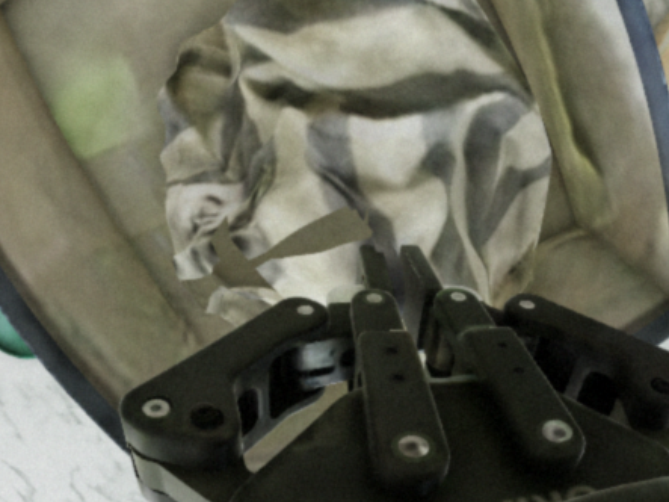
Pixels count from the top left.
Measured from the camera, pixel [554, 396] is 8.0 cm away.
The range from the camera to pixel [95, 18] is 22.4 cm.
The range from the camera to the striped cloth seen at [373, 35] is 16.2 cm.
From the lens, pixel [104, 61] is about 23.4 cm away.
